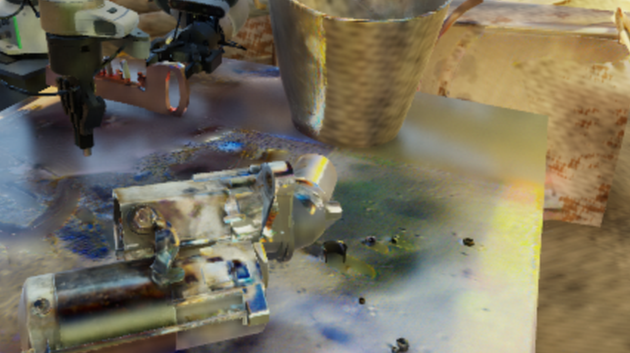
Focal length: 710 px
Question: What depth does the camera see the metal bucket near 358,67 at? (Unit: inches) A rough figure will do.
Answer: 45 inches.

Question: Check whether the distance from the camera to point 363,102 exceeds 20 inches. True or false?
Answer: True.

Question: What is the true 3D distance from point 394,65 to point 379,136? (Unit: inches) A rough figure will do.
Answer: 6 inches.

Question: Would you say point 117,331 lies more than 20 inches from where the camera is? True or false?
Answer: True.

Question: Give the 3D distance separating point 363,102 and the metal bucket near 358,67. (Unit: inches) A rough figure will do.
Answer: 3 inches.

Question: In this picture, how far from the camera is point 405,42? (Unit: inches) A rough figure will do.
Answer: 44 inches.

